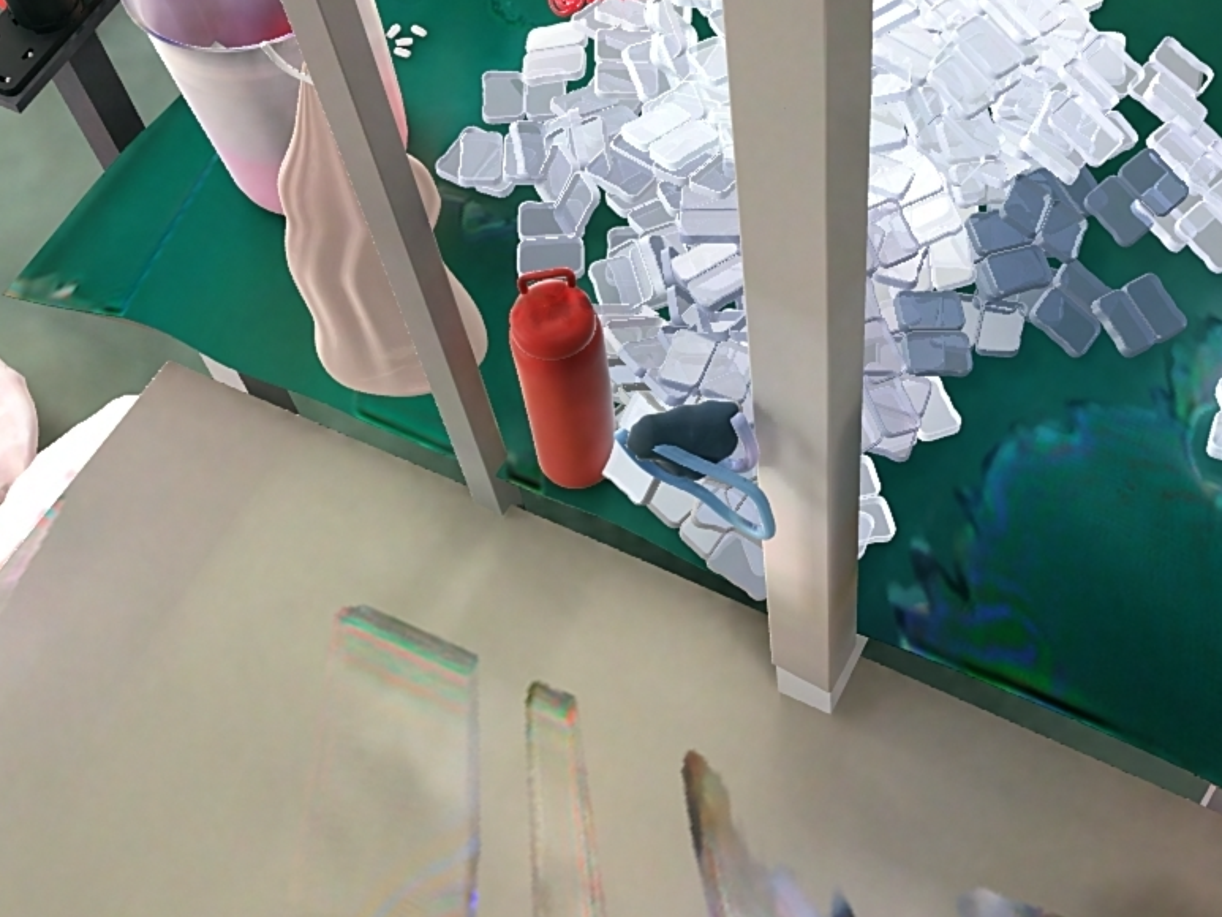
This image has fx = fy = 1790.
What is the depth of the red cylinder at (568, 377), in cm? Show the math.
Physical span: about 6.8 cm
Opposite edges: (520, 385), (610, 371)
Span in the image = sqrt((610 - 520)^2 + (385 - 371)^2) = 91 px
Distance from the camera = focal length * physical span / span in the image = 1790 * 6.8 / 91 = 133.8 cm
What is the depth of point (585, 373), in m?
1.307
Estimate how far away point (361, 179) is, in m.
1.128
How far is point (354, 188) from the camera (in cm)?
114.3
